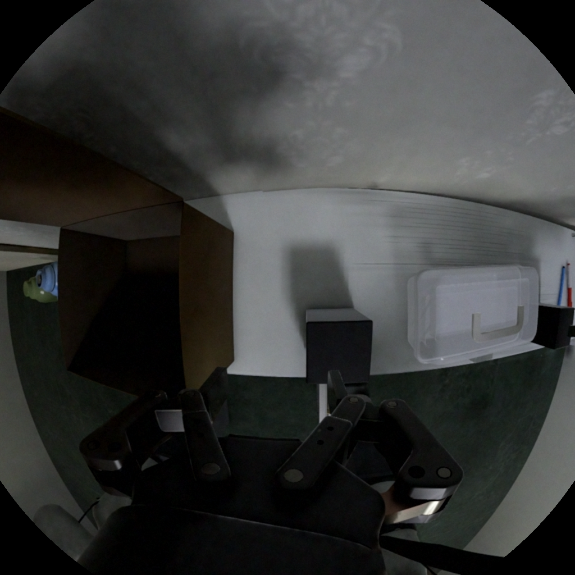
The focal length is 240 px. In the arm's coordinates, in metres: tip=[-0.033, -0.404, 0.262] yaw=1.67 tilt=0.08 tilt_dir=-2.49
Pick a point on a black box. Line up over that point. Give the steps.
Black box: pixel (350, 340)
Spot straight below the gripper: (296, 317)
Error right in the picture ≈ 0.075 m
Error up in the picture ≈ -0.010 m
Picture right, in the arm's axes = (cos(yaw), sin(yaw)) = (cos(1.67), sin(1.67)) = (-0.099, 0.995)
Picture up, in the arm's axes = (-sin(yaw), cos(yaw)) = (-0.995, -0.099)
Move = error right × picture right + error up × picture up = 0.075 × (-0.099, 0.995) + (-0.010) × (-0.995, -0.099) = (0.003, 0.076) m
Target = tip + move = (-0.033, -0.404) + (0.003, 0.076) = (-0.030, -0.328) m
Length of the move = √(0.003² + 0.076²) = 0.076 m
Lined up before moving (within 0.02 m)? 0.076 ≥ 0.02, so no
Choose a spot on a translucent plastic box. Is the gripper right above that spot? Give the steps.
Translucent plastic box: pixel (485, 314)
Spot straight below the gripper: (296, 317)
Error right in the picture ≈ 0.289 m
Error up in the picture ≈ 0.018 m
Picture right, in the arm's axes = (cos(yaw), sin(yaw)) = (cos(1.67), sin(1.67)) = (-0.099, 0.995)
Picture up, in the arm's axes = (-sin(yaw), cos(yaw)) = (-0.995, -0.099)
Move = error right × picture right + error up × picture up = 0.289 × (-0.099, 0.995) + 0.018 × (-0.995, -0.099) = (-0.047, 0.286) m
Target = tip + move = (-0.033, -0.404) + (-0.047, 0.286) = (-0.080, -0.118) m
Length of the move = √((-0.047)² + 0.286²) = 0.290 m
Lined up (within 0.02 m)? 0.290 ≥ 0.02, so no
